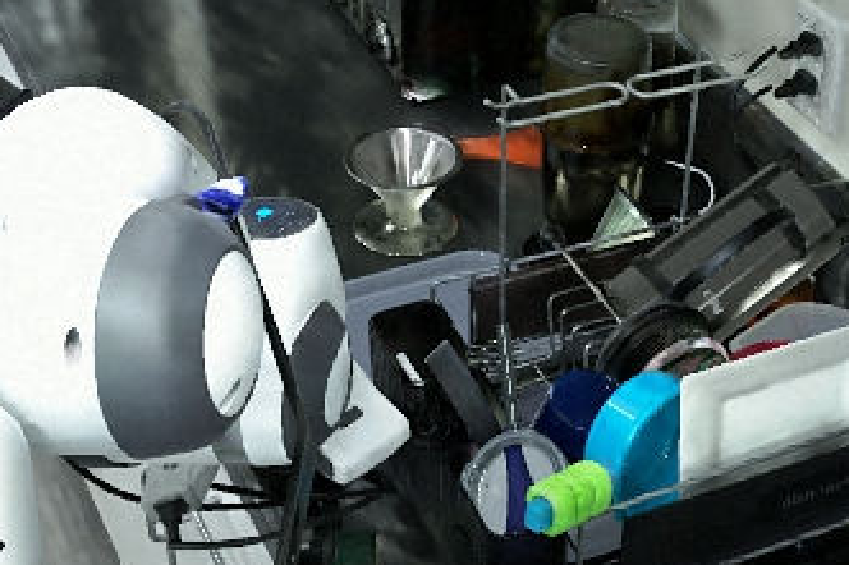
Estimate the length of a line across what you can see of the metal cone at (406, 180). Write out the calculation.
True size ≈ 13.1 cm
Edge pixels: (398, 125), (417, 255)
Size in the image = √((417 − 398)² + (255 − 125)²) = 131 px
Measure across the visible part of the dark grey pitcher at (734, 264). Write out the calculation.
True size ≈ 9.3 cm
Edge pixels: (698, 216), (766, 306)
Size in the image = √((766 − 698)² + (306 − 216)²) = 113 px
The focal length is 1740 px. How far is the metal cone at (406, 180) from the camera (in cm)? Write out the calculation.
Distance from the camera = focal length × true size / size in the image = 1740 × 13.1 / 131 = 174.0 cm
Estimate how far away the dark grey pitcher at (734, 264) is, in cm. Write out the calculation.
Distance from the camera = focal length × true size / size in the image = 1740 × 9.3 / 113 = 143.2 cm
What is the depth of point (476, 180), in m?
1.791
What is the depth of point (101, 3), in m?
2.034
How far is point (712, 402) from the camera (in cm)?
122.3
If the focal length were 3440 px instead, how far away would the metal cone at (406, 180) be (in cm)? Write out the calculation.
Distance from the camera = focal length × true size / size in the image = 3440 × 13.1 / 131 = 344.0 cm
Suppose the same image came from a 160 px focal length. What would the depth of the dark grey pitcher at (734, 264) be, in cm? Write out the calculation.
Distance from the camera = focal length × true size / size in the image = 160 × 9.3 / 113 = 13.2 cm
